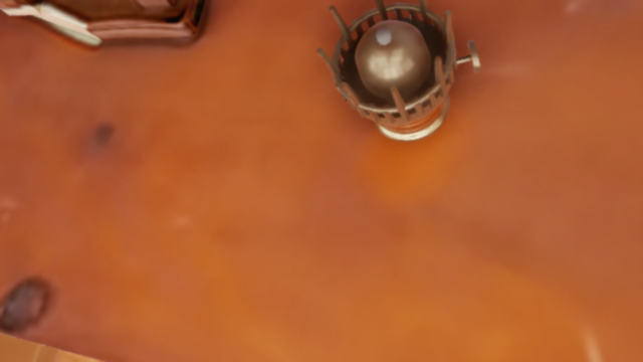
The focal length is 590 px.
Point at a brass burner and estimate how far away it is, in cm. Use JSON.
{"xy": [401, 59], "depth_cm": 14.3}
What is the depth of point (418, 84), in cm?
15.0
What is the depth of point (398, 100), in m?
0.14
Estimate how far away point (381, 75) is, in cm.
14.5
